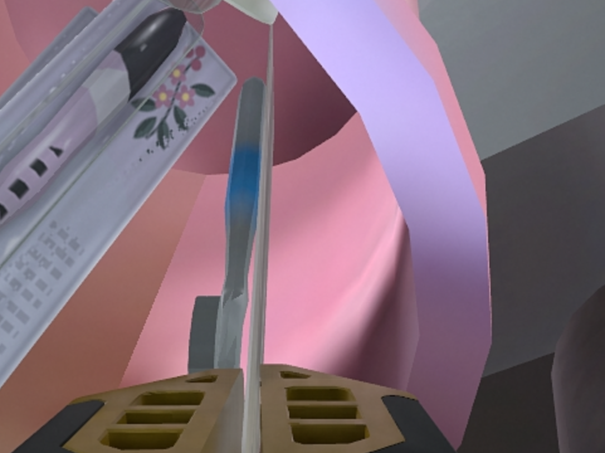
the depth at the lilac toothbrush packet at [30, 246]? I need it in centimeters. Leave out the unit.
28.7

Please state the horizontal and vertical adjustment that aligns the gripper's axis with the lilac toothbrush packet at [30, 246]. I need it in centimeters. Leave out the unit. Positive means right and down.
(-7.5, 1.9)

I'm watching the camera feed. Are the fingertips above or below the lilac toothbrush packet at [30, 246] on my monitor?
below

